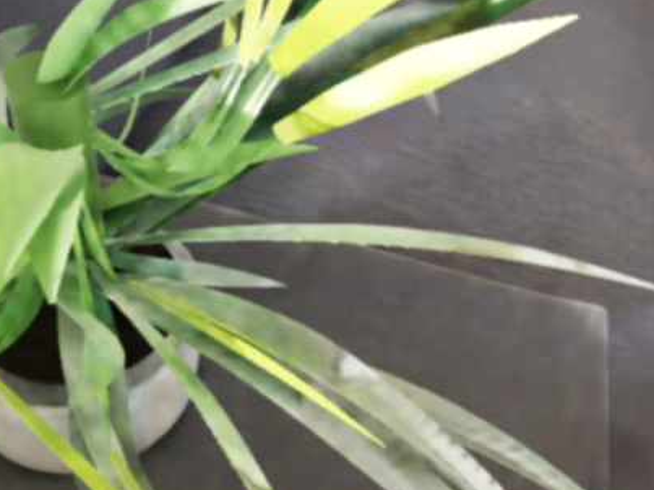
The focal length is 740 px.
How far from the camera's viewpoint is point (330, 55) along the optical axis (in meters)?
0.367

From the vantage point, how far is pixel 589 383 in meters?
0.479

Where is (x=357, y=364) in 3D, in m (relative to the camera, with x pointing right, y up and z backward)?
(0.015, -0.039, -0.256)

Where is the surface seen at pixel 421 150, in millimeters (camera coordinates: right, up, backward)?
(111, 103, -794)

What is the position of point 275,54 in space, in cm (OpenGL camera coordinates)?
(-1.2, 6.0, -23.9)

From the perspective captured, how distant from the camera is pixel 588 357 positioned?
48.8 cm

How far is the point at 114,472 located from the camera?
0.821 feet

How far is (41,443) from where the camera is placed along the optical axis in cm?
37.1

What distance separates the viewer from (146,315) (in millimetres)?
318

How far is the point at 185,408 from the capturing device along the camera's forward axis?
431 mm

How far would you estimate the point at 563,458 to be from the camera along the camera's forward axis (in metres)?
0.447

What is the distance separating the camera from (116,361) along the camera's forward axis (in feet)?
0.745
